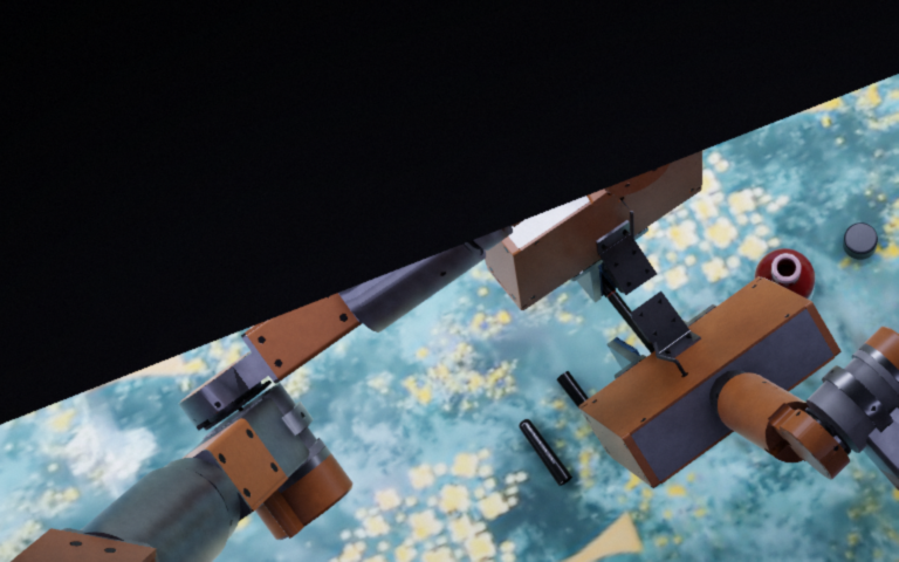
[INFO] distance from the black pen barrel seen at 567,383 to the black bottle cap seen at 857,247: 0.24 m
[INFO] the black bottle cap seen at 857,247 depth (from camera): 2.07 m
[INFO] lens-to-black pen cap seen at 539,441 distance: 2.04 m
